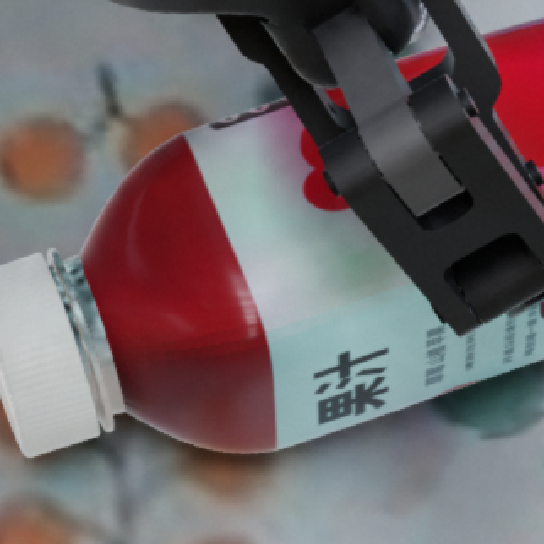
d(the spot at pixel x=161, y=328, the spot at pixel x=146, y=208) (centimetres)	2.7
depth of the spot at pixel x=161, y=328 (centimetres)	60.5
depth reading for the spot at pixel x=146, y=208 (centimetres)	61.5
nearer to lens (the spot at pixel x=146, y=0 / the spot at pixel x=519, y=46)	spot at pixel x=146, y=0
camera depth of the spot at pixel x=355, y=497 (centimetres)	64.3
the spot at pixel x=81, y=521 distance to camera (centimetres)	64.1
